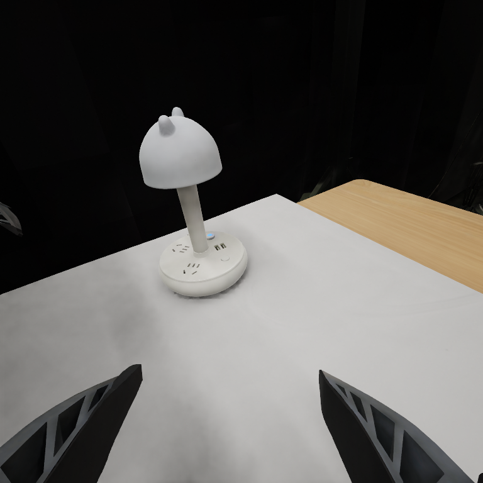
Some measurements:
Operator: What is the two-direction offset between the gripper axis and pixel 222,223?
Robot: Left: 1.1 inches and up: 0.2 inches.
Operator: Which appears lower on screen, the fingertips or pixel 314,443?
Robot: Pixel 314,443.
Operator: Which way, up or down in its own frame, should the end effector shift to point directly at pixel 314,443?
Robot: Down.
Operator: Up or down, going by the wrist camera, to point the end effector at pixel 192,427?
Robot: Down.
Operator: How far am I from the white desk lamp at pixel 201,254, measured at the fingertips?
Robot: Approximately 10.2 inches.
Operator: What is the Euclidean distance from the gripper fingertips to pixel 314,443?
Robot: Approximately 5.3 inches.
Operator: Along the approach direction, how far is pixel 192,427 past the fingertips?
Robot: Approximately 3.3 inches.
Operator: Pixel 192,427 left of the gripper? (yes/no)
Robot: Yes.
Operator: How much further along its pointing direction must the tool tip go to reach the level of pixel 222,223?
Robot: Approximately 15.6 inches.
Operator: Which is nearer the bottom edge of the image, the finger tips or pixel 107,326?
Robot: The finger tips.
